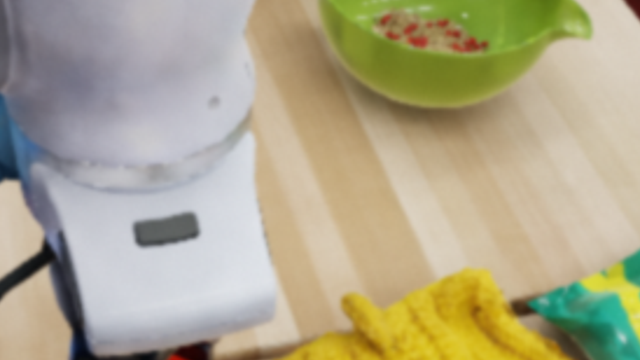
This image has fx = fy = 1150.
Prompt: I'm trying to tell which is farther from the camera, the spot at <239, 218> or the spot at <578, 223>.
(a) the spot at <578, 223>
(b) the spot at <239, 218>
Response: (a)

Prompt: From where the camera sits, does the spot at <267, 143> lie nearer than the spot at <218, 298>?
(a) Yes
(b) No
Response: (b)

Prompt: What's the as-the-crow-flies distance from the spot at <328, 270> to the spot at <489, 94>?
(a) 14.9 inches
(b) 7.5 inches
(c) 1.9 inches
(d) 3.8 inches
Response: (b)

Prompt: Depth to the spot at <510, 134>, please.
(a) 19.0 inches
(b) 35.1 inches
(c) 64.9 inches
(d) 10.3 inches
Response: (b)

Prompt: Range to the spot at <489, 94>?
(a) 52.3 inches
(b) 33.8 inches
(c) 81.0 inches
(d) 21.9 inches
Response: (b)

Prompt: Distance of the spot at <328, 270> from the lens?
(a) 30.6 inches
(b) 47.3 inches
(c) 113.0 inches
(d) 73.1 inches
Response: (a)

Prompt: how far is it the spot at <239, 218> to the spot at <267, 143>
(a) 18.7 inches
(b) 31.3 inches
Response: (a)

